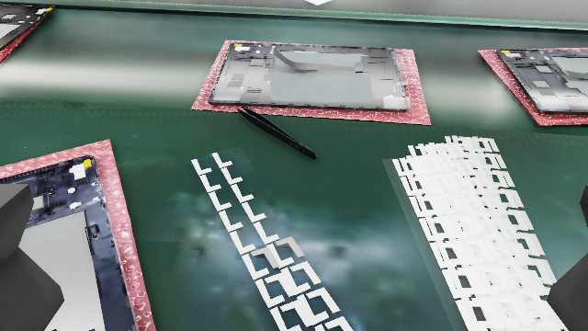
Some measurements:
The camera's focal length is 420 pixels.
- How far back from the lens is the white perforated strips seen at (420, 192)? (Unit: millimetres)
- 401 mm
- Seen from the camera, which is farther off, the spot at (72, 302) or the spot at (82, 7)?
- The spot at (82, 7)
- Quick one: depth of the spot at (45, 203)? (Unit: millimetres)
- 382 mm
